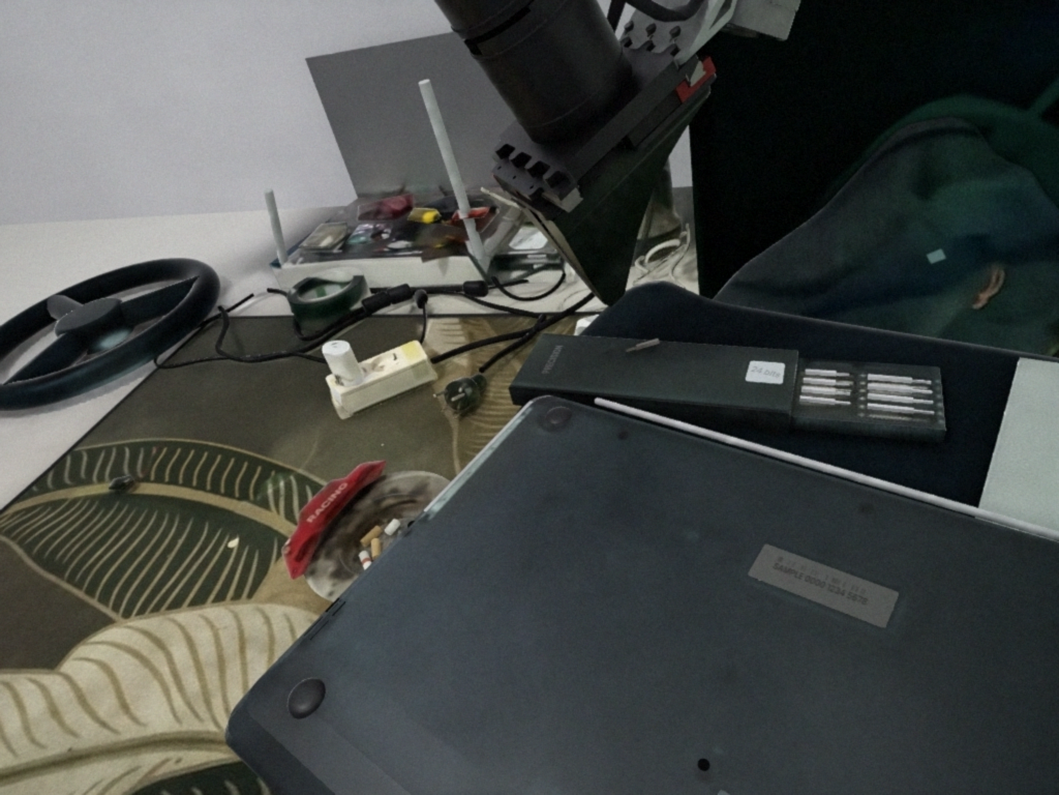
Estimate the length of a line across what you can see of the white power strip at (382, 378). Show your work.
Physical size ~ 12.1 cm
Edges: (335, 398), (428, 359)
Size in pixels = sqrt((428 - 335)**2 + (398 - 359)**2) = 101 px
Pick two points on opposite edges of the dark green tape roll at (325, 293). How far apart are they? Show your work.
Physical size ~ 11.3 cm
Edges: (293, 314), (364, 278)
Size in pixels = sqrt((364 - 293)**2 + (314 - 278)**2) = 80 px
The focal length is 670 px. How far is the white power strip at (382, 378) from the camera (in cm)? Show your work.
Depth = focal length * physical size / size in pixels = 670 * 12.1 / 101 = 80.3 cm
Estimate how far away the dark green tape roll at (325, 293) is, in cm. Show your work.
Depth = focal length * physical size / size in pixels = 670 * 11.3 / 80 = 94.6 cm
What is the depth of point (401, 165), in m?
1.180
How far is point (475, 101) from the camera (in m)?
1.063
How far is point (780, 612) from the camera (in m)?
0.241
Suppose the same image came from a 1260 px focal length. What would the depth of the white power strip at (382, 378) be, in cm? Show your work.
Depth = focal length * physical size / size in pixels = 1260 * 12.1 / 101 = 151.0 cm
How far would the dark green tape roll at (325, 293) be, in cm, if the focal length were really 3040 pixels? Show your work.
Depth = focal length * physical size / size in pixels = 3040 * 11.3 / 80 = 429.4 cm
